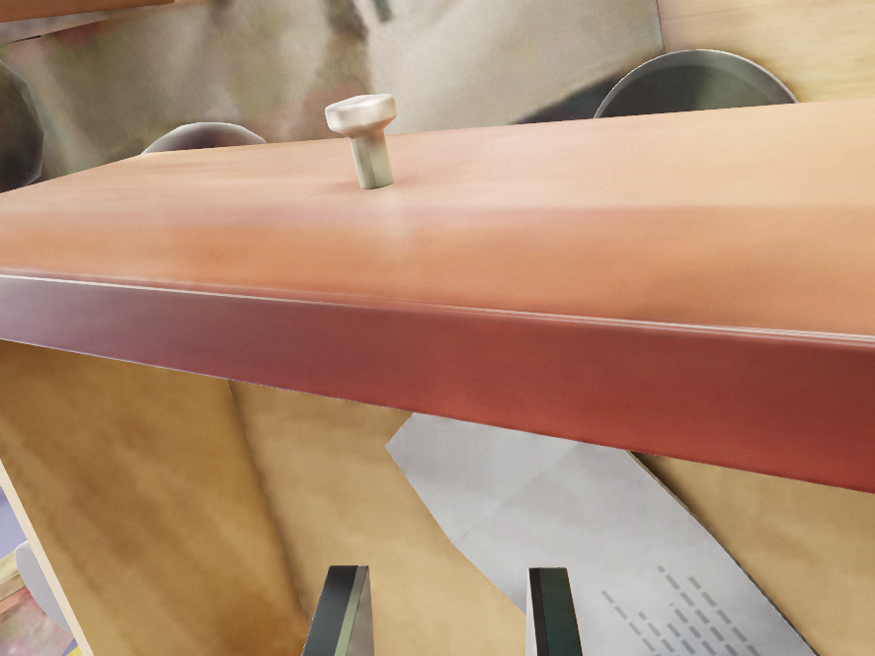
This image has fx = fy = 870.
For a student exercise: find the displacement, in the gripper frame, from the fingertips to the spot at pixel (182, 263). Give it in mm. 43 millimetres to the left, 63 millimetres up, 5 millimetres forward
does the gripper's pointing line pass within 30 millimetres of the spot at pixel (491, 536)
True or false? False
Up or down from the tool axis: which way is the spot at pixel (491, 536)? Down
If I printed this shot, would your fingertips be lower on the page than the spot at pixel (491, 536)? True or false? True
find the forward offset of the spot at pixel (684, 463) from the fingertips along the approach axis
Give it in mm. 70 millimetres
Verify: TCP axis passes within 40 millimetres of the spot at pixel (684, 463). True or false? False
